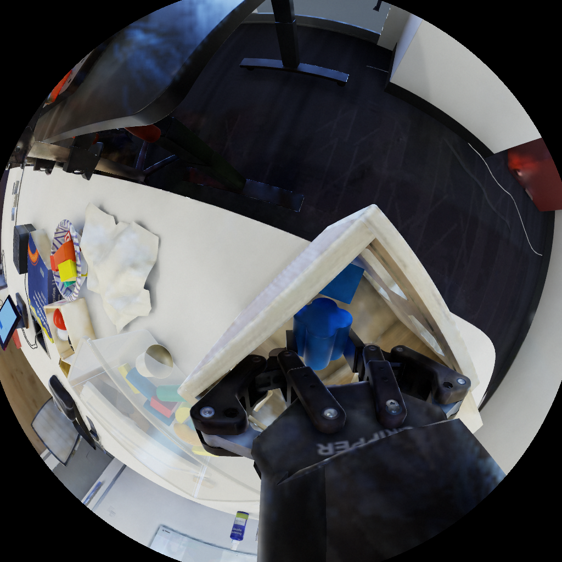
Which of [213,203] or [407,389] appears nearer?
[407,389]

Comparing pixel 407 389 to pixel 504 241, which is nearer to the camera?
pixel 407 389

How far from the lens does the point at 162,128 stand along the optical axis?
11.03 inches

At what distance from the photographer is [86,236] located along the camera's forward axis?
0.710 ft

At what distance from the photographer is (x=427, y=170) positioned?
31.17 inches

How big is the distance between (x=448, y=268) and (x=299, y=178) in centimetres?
94.0

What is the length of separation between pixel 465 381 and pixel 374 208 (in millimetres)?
98

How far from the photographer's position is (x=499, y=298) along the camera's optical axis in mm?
855

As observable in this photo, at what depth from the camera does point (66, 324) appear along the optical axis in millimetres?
219

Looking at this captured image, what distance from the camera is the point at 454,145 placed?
72.0 cm

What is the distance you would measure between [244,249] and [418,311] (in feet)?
0.590

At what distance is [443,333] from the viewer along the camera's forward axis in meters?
0.074

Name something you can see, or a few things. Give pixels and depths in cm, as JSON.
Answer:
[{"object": "crumpled white sheet", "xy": [122, 251], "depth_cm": 21.2}, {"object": "blue block", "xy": [315, 326], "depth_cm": 13.5}, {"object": "orange-red block", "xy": [69, 251], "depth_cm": 20.0}, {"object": "yellow block", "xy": [69, 274], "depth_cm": 19.9}]

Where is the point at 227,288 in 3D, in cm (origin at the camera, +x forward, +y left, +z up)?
(23.3, 6.2, -0.9)

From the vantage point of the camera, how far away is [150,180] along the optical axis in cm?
95.4

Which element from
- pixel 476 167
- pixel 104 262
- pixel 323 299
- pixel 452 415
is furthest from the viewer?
pixel 476 167

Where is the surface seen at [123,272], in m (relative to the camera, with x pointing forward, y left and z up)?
(0.205, 0.197, 0.011)

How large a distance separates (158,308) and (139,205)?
0.148 meters
